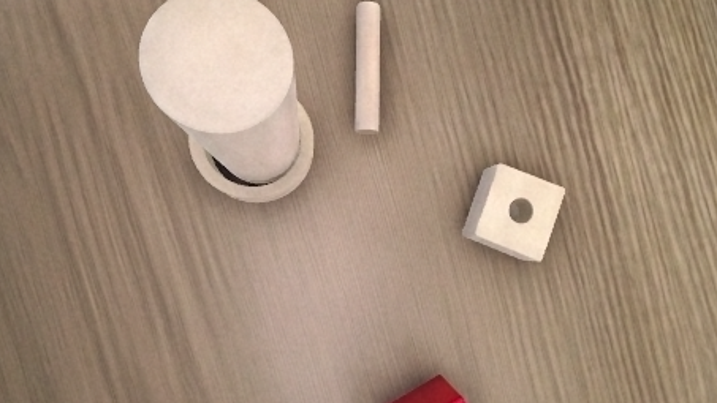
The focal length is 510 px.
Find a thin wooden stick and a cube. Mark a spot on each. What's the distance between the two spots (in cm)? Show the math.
Thin wooden stick: pixel (363, 70), depth ~ 19.0 cm
Cube: pixel (518, 217), depth ~ 20.4 cm
Difference across the image ~ 8.2 cm
Depth difference = 20.4 - 19.0 = 1.4 cm
Total distance = sqrt(difference across the image**2 + depth difference**2) = sqrt(8.2**2 + 1.4**2) = 8.3 cm
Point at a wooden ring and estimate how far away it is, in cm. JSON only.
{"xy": [280, 185], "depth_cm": 17.5}
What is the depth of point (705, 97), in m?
0.23
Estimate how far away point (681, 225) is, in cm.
22.3
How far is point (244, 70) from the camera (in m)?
0.10
